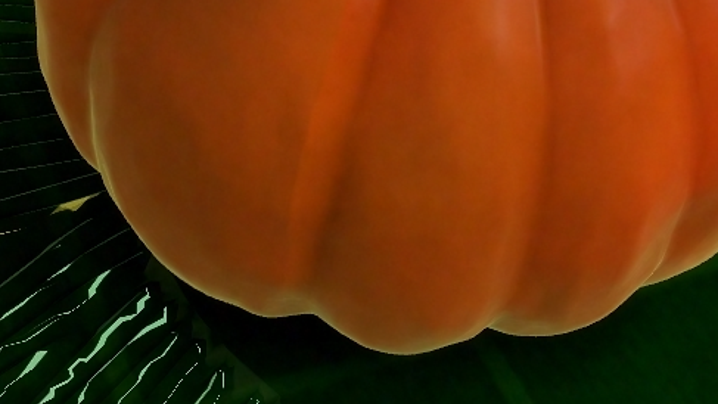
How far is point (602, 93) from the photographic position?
0.439 ft

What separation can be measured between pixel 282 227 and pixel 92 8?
2.8 cm

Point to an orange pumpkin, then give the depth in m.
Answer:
(397, 131), 0.133 m

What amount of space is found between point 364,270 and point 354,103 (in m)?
0.017

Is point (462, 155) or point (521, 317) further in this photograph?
point (521, 317)

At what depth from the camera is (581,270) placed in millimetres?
146

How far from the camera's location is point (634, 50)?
13.4cm

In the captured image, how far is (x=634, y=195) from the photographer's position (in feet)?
0.457

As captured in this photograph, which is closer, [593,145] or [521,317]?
[593,145]

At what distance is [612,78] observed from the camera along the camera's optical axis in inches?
5.26

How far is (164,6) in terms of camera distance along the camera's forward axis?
0.137 m

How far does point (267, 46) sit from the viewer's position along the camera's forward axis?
0.133 meters

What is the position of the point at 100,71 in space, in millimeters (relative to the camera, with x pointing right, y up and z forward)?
(-24, 12, 146)

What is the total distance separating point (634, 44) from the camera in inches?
5.27

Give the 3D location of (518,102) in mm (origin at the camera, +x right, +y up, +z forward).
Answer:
(14, 9, 133)

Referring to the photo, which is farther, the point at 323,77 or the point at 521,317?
the point at 521,317

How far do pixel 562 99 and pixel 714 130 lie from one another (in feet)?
0.057
